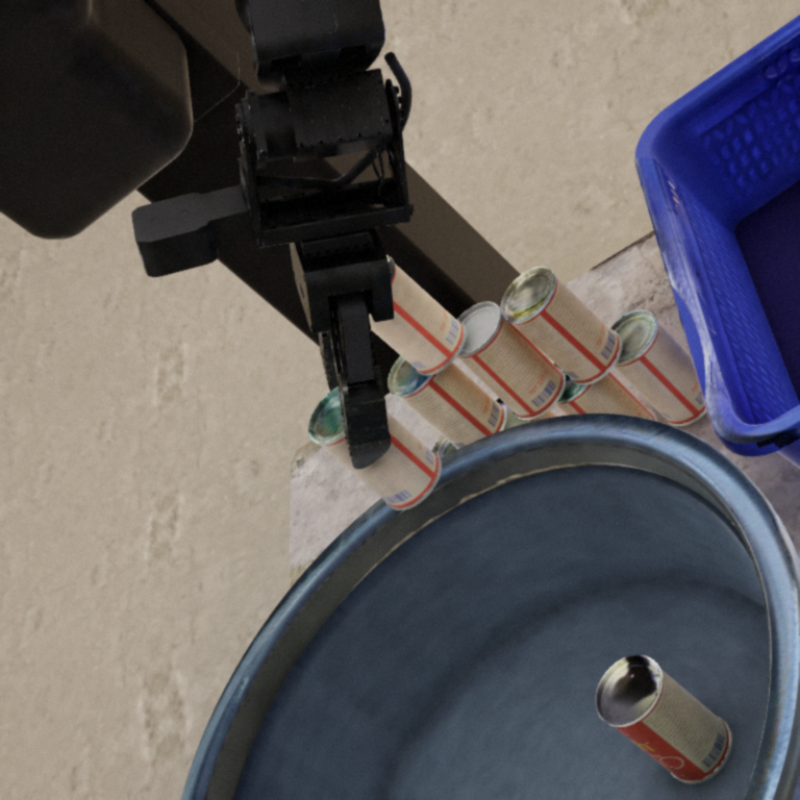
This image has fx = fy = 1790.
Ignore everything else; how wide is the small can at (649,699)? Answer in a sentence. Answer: A grasp on the small can at (649,699) requires a jaw opening of about 4.8 centimeters.
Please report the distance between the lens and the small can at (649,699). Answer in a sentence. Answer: Looking through the camera, the small can at (649,699) is about 114.6 centimeters away.
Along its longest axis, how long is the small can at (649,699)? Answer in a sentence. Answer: The longest side of the small can at (649,699) is approximately 10.1 centimeters.
